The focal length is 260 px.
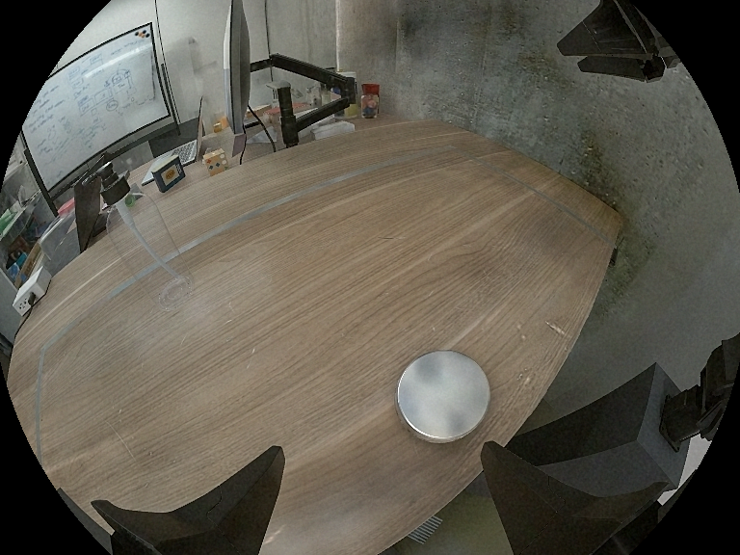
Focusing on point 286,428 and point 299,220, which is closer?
point 286,428

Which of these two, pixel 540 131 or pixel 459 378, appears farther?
pixel 540 131

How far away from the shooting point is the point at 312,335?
9.98 inches

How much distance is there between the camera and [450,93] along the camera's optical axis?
0.724 meters

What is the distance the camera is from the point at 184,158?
73.4 cm

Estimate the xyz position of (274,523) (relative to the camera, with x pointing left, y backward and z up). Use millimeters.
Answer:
(76, -132, -195)

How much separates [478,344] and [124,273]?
0.546m

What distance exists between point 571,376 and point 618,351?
258 millimetres

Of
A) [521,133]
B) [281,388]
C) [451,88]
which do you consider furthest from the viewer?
[451,88]

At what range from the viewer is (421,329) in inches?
10.19

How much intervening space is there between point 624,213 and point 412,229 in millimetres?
631

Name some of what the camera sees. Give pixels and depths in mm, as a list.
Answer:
- dispenser bottle (148, 246): 204 mm
- dark blue tin (171, 168): 576 mm
- jar lid (456, 395): 196 mm

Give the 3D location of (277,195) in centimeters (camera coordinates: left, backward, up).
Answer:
(16.7, -43.9, 15.0)

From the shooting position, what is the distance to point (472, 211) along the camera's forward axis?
40.4 centimetres

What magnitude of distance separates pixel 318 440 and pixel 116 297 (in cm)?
39.0

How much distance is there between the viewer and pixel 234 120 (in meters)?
0.484

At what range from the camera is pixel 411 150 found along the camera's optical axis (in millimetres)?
581

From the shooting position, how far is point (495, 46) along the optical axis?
49.4 cm
